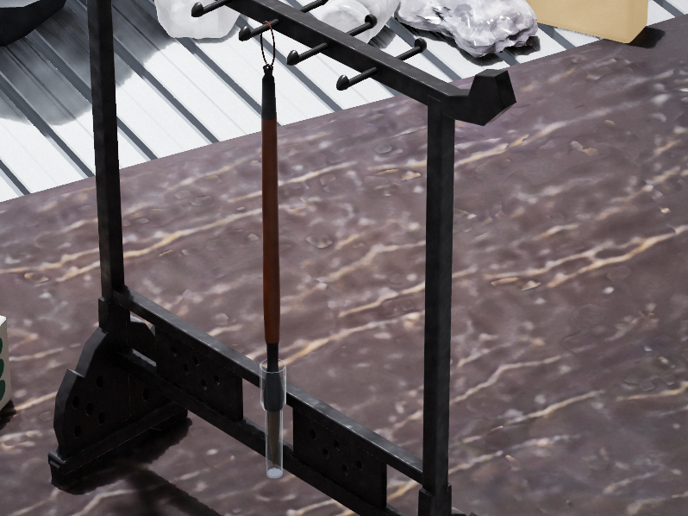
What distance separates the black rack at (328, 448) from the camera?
5.3 feet.
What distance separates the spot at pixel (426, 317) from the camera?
4.9 feet.
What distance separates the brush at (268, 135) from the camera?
5.0 feet.
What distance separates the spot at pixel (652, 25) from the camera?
7.1 feet.
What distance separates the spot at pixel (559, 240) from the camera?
6.3 feet.
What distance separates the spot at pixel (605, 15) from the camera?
7.0 feet.
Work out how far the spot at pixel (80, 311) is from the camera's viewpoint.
6.1 feet.
